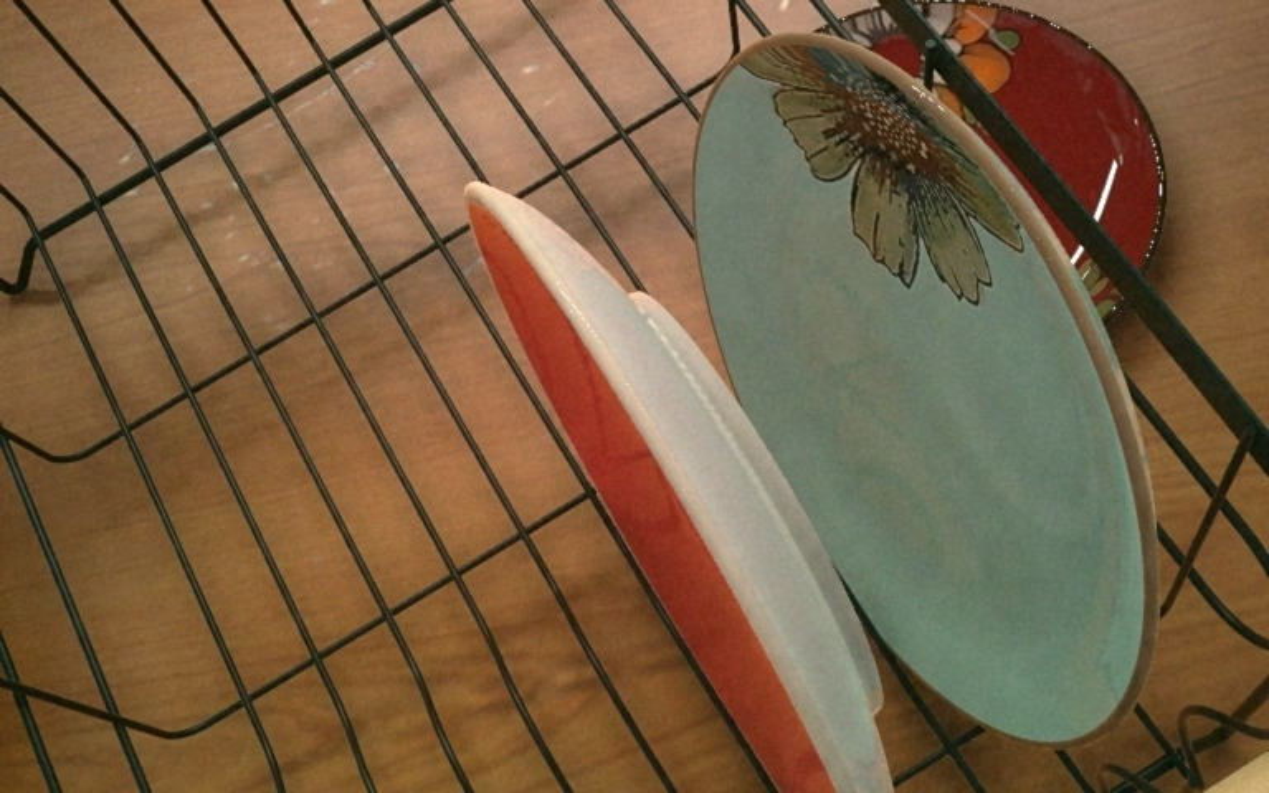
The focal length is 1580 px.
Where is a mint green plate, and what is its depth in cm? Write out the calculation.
Position in the image: (988, 474)
Endpoints: (740, 52), (1129, 713)
Apparent size = sqrt((1129 - 740)^2 + (713 - 52)^2) = 767 px
Physical size: about 19.4 cm
Depth = focal length * physical size / apparent size = 1580 * 19.4 / 767 = 40.0 cm
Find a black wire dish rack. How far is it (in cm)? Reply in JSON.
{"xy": [25, 714], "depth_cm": 43.4}
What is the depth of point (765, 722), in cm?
48.5
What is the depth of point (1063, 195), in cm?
39.1
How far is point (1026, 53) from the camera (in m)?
0.57
